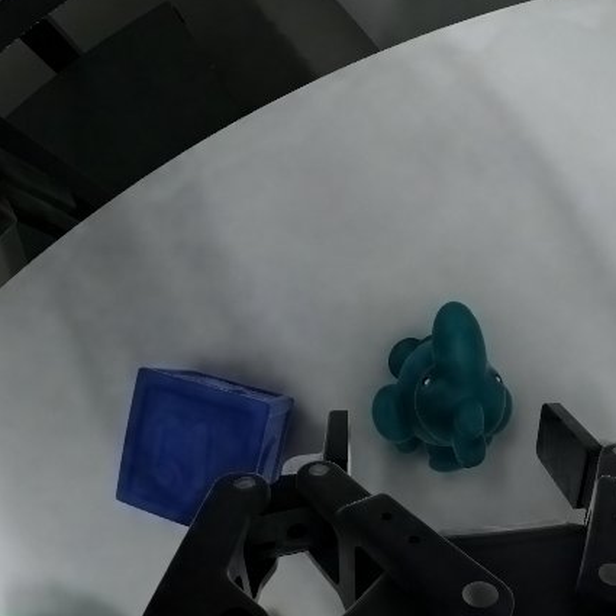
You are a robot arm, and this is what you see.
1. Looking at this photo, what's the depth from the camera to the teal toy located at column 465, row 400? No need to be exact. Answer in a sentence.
The camera is 14 cm from the teal toy located at column 465, row 400.
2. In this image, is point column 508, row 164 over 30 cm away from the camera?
no
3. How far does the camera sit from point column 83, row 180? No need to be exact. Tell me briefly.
Roughly 58 cm.
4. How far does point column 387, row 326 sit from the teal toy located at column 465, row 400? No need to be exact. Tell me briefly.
Estimated: 8 cm.
